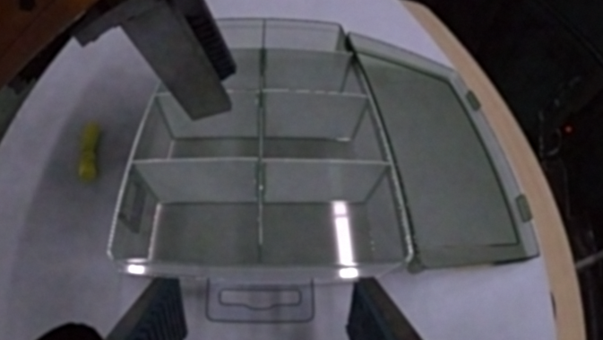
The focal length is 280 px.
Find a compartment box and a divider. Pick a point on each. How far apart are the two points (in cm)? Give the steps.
Compartment box: pixel (422, 211), depth ≈ 13.4 cm
Divider: pixel (337, 178), depth ≈ 13.6 cm
Difference across the image ≈ 5.2 cm
Depth difference = 13.6 - 13.4 = 0.2 cm
Straight-line distance = √(difference across the image² + depth difference²) = √(5.2² + 0.2²) = 5.2 cm
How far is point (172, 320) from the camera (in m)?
0.077
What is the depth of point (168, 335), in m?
0.073
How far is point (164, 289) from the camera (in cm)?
7.8
